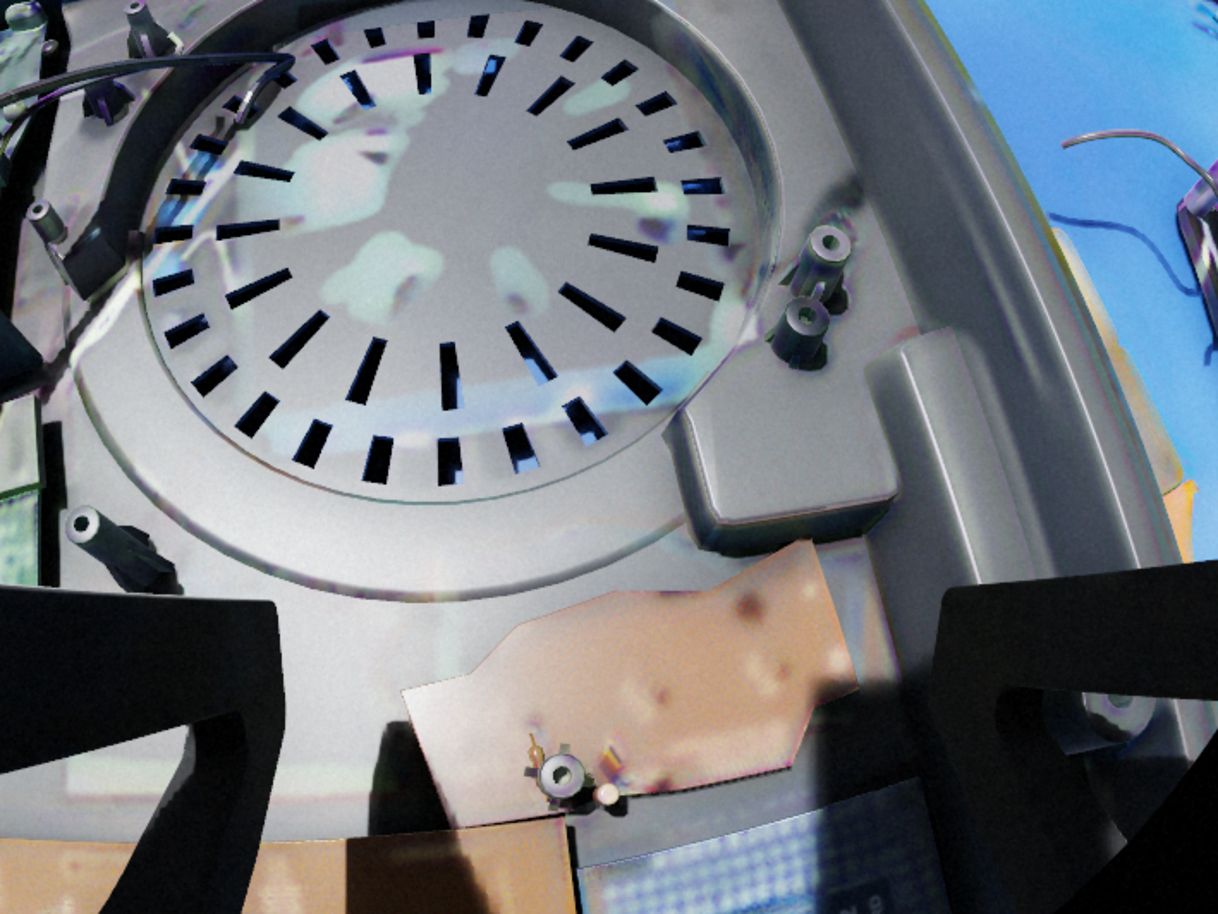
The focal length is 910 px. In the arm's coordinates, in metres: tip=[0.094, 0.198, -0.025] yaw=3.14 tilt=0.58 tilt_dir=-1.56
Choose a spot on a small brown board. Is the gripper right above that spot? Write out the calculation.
Small brown board: pixel (689, 658)
Going straight down, the gripper lands at: (596, 698)
Error right in the picture ≈ 0.013 m
Error up in the picture ≈ 0.005 m
Picture right, in the arm's axes = (cos(yaw), sin(yaw)) = (cos(3.14), sin(3.14)) = (-1.000, 0.002)
Picture up, in the arm's axes = (-sin(yaw), cos(yaw)) = (-0.002, -1.000)
Move = error right × picture right + error up × picture up = 0.013 × (-1.000, 0.002) + 0.005 × (-0.002, -1.000) = (-0.013, -0.005) m
Goal = tip + move = (0.094, 0.198) + (-0.013, -0.005) = (0.081, 0.193) m
Length of the move = √((-0.013)² + (-0.005)²) = 0.014 m
Lined up (within 0.02 m)? 0.014 < 0.02, so yes
